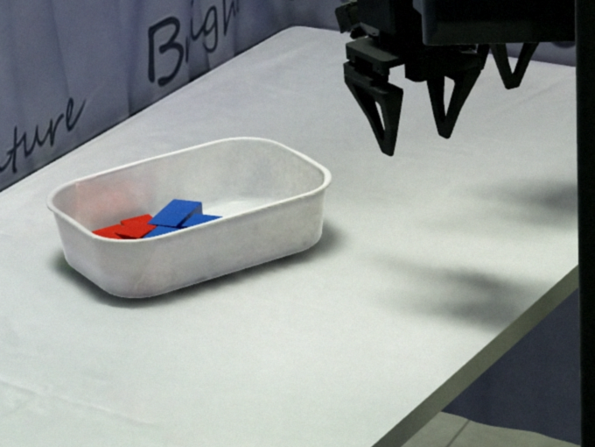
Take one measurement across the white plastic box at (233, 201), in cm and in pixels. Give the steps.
Physical size ≈ 27.2 cm
Endpoints: (63, 253), (330, 172)
Size in pixels = √((330 - 63)² + (253 - 172)²) = 279 px
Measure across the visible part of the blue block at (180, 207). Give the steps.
Physical size ≈ 3.7 cm
Endpoints: (165, 206), (202, 210)
Size in pixels = √((202 - 165)² + (210 - 206)²) = 37 px
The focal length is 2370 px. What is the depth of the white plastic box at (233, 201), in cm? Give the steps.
Distance from the camera = focal length · physical size / size in pixels = 2370 · 27.2 / 279 = 231.1 cm
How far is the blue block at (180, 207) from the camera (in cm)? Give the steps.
Distance from the camera = focal length · physical size / size in pixels = 2370 · 3.7 / 37 = 237.0 cm
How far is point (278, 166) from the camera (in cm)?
239.8
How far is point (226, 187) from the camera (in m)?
2.43
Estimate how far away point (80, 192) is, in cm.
234.5
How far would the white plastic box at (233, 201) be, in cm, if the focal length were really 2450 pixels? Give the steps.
Distance from the camera = focal length · physical size / size in pixels = 2450 · 27.2 / 279 = 238.9 cm
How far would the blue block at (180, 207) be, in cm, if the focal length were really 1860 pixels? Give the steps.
Distance from the camera = focal length · physical size / size in pixels = 1860 · 3.7 / 37 = 186.0 cm
